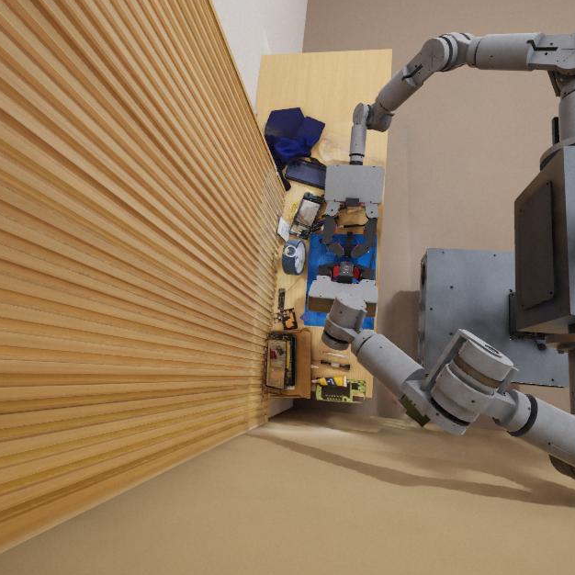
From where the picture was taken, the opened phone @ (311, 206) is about 1.39 m away.
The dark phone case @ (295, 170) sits 1.44 m from the camera.
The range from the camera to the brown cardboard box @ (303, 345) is 1.27 m.
